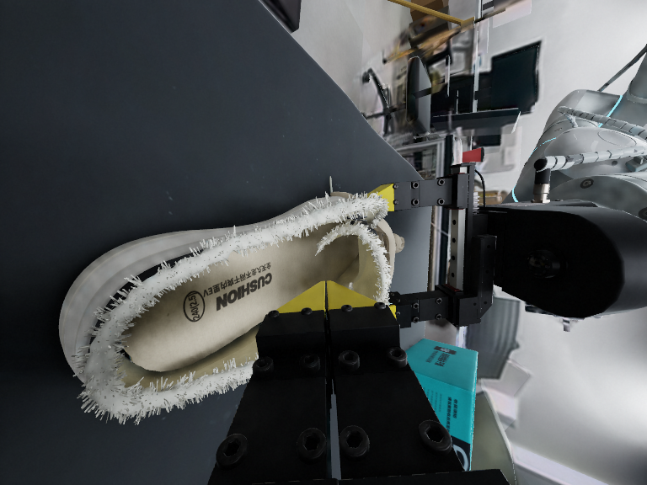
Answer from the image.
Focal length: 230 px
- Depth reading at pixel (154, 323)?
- 11.2 centimetres.
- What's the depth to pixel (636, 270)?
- 11.1 centimetres.
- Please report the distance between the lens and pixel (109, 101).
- 11.2 centimetres.
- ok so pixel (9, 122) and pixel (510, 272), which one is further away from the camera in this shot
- Pixel (510, 272).
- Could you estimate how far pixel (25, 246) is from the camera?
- 9.3 centimetres.
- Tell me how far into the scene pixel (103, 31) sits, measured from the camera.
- 10.9 centimetres.
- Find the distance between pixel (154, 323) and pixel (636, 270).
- 23.2 centimetres.
